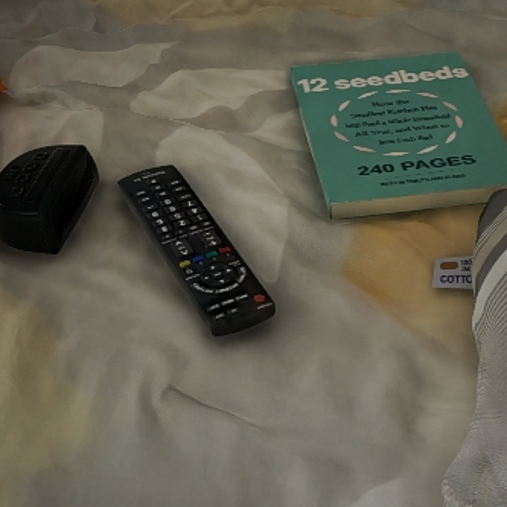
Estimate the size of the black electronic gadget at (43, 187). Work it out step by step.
Real size ≈ 9.8 cm
Opposite edges: (10, 246), (68, 144)
Size in pixels = √((68 − 10)² + (246 − 144)²) = 117 px
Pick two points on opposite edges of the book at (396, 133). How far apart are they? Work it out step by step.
Real size ≈ 16.8 cm
Opposite edges: (309, 143), (494, 123)
Size in pixels = √((494 − 309)² + (143 − 123)²) = 186 px
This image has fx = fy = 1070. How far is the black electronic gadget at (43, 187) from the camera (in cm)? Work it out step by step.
Distance = focal length × real size / size in pixels = 1070 × 9.8 / 117 = 89.6 cm
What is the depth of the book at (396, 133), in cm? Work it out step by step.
Distance = focal length × real size / size in pixels = 1070 × 16.8 / 186 = 96.6 cm
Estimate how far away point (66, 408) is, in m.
0.70
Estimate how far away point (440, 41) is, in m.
1.10
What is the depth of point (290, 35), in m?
1.09
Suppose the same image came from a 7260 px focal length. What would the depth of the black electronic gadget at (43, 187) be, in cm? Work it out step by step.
Distance = focal length × real size / size in pixels = 7260 × 9.8 / 117 = 608.1 cm
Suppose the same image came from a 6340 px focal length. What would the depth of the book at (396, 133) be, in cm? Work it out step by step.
Distance = focal length × real size / size in pixels = 6340 × 16.8 / 186 = 572.6 cm
